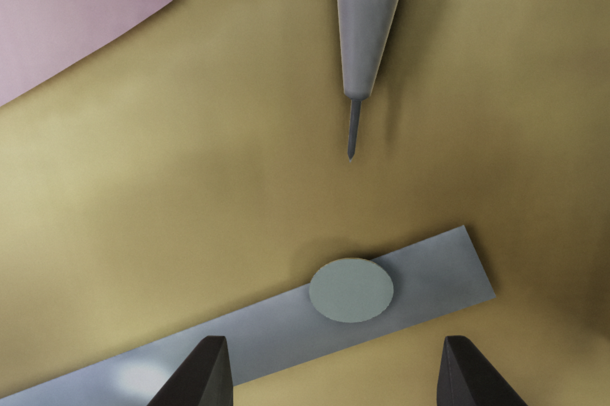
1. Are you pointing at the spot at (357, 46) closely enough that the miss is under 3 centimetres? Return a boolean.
false
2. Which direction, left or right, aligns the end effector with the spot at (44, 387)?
left
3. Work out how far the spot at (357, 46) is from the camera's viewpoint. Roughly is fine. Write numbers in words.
eight centimetres
